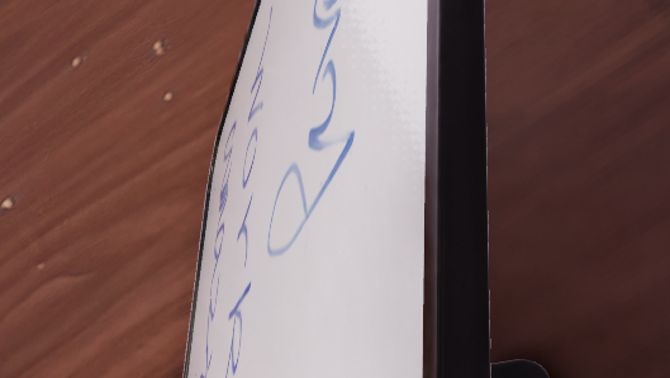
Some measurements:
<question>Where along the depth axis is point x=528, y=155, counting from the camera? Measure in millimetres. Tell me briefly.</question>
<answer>388 mm.</answer>
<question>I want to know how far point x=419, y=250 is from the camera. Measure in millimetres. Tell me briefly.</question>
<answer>Maybe 117 mm.</answer>
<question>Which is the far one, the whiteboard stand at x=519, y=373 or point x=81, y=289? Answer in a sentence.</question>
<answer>I'd go with point x=81, y=289.</answer>
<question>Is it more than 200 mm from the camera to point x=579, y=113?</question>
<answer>yes</answer>
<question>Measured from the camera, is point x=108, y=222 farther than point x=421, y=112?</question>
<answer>yes</answer>
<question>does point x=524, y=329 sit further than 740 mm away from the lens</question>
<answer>no</answer>
